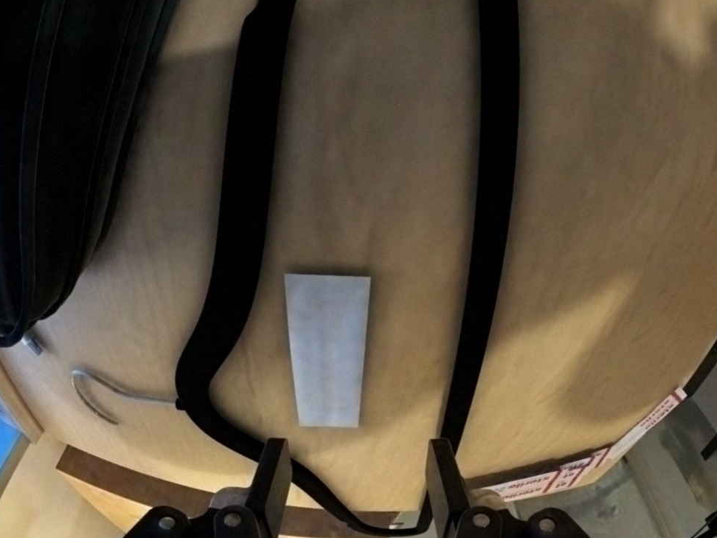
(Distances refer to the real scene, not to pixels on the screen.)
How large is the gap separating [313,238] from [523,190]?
7.4cm

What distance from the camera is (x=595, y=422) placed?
0.18 metres

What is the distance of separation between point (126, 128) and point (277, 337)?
3.80 inches

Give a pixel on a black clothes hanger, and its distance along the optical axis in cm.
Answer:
(209, 335), 12.4 cm

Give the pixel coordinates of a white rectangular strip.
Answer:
[321,353]

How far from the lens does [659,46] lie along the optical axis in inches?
2.90

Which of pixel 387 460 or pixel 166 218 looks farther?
pixel 387 460

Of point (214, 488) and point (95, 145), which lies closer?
point (95, 145)

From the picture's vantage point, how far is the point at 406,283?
12.2cm

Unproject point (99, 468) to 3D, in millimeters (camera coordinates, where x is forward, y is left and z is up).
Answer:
(360, 407, -315)

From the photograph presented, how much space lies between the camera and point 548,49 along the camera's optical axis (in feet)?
0.27

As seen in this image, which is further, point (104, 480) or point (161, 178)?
point (104, 480)

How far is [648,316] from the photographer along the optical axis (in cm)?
13.6

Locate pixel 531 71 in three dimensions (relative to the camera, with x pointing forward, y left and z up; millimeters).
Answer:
(86, -55, 62)

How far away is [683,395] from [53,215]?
395mm

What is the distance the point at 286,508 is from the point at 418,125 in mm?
507

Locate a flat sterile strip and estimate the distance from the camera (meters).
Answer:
(533,483), 0.196 meters

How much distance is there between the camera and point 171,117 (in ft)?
0.30

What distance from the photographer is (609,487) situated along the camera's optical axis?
44.18 inches

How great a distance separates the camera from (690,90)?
80 millimetres
